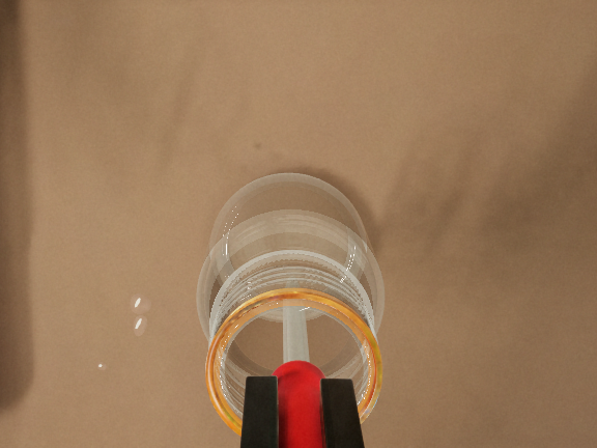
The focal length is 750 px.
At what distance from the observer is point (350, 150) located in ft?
0.860

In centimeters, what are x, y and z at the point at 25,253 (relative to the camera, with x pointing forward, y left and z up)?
(26.9, 9.9, -1.1)

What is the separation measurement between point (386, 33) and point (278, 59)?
0.121 feet

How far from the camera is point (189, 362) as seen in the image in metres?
0.283

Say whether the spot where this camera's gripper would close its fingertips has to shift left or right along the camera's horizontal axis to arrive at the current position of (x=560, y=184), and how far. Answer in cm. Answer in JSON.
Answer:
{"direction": "right", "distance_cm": 9.2}

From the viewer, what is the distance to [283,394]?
16.8cm

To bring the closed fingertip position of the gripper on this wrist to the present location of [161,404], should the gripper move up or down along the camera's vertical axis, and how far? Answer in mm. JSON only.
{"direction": "down", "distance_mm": 28}

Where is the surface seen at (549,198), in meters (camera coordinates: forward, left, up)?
(0.269, -0.089, 0.009)

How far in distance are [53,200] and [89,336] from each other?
0.053 m

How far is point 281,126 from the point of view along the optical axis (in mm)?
259

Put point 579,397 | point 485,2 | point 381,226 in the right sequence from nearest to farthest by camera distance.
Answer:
point 485,2 < point 381,226 < point 579,397

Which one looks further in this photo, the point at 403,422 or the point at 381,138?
the point at 403,422

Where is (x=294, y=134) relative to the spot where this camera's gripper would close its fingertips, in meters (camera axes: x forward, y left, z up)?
(0.099, 0.002, 0.073)

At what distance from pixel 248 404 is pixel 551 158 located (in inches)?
6.51

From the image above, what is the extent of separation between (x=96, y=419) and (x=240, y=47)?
0.152m

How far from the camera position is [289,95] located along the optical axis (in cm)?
25.6

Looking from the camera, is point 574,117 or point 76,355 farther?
point 76,355

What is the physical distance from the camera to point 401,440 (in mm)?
295

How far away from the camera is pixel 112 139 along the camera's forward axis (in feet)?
0.848

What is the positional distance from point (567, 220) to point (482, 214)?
3.1 centimetres

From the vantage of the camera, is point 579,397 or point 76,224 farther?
point 579,397

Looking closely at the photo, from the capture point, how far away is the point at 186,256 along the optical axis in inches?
10.68

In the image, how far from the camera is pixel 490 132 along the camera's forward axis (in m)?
0.262

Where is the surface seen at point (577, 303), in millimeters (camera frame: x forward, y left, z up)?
(280, -103, -29)

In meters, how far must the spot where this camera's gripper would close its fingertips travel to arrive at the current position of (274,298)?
0.027

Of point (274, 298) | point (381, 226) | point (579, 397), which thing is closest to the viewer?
point (274, 298)

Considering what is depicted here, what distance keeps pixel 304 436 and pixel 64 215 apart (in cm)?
15.1
